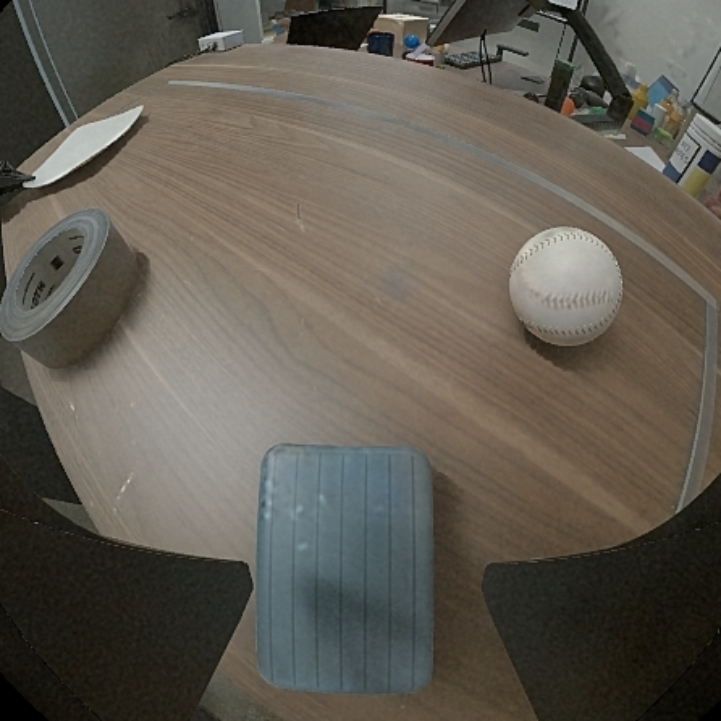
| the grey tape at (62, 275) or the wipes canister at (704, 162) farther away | The wipes canister |
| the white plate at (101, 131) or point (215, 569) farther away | The white plate at (101, 131) |
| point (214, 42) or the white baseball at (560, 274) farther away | Point (214, 42) |
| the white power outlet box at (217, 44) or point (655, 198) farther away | The white power outlet box at (217, 44) |
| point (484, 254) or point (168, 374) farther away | Point (484, 254) |
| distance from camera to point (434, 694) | 121 mm |
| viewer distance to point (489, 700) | 115 mm |
